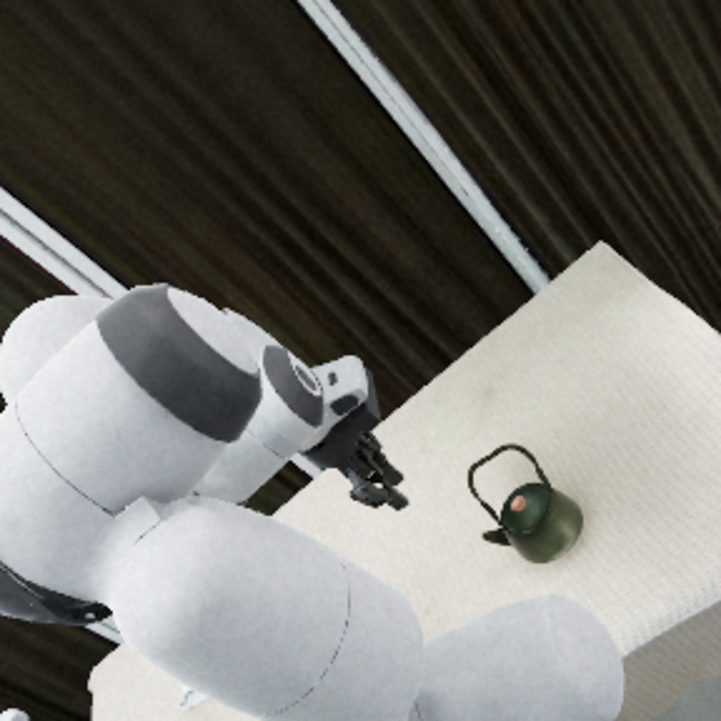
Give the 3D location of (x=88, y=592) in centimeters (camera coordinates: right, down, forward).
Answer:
(-15.0, 12.8, 47.3)

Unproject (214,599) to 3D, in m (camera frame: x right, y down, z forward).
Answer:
(-0.074, 0.120, 0.431)

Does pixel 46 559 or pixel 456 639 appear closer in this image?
pixel 46 559

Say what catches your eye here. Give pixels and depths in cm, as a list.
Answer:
- dark green kettle (562, 526): 105.5 cm
- dark green teapot (516, 514): 107.0 cm

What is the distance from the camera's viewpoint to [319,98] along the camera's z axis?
5.254 ft

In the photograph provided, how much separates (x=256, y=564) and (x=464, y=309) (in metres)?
1.454

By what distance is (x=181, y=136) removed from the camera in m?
1.478

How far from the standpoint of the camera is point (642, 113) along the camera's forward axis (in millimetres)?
1559

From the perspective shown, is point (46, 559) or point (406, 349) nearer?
point (46, 559)

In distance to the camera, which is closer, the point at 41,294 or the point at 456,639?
the point at 456,639

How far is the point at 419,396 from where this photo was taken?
1.457 m

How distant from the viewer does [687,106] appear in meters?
1.529

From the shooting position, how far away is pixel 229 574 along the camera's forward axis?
43.7cm

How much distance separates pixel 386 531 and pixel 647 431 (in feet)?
1.359

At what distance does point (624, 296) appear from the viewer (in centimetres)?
128.6

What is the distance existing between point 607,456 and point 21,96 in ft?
3.228

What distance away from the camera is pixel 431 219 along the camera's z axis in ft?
5.841

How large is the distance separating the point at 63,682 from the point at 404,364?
3.239 feet
